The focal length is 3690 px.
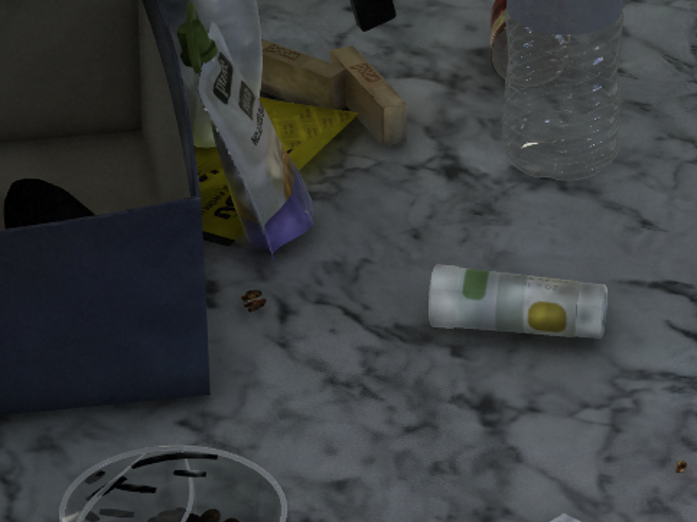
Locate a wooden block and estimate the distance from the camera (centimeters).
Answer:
(388,105), 205.3 centimeters

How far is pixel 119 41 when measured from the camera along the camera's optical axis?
2.039m

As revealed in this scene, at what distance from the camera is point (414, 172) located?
6.700ft

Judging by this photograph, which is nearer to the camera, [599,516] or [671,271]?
[599,516]

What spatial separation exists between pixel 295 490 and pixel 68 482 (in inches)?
4.35

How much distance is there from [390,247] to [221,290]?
0.324 ft

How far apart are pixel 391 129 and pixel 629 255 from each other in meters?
0.173

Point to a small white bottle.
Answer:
(557, 313)

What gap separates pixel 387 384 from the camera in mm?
1862

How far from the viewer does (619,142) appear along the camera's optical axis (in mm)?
2069

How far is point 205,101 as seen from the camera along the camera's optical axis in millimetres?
1905

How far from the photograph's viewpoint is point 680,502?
1774 millimetres

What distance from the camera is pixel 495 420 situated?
1.834 m

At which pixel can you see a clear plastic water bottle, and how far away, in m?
[582,120], 2.008 m

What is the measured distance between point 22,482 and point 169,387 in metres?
0.098

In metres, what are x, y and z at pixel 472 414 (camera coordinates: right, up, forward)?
(0.062, -0.077, 1.839)

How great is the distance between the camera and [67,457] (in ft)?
5.934

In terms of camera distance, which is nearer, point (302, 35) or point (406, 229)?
point (406, 229)

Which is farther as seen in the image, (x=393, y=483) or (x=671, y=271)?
(x=671, y=271)

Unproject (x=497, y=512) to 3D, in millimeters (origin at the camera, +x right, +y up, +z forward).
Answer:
(71, -121, 1768)
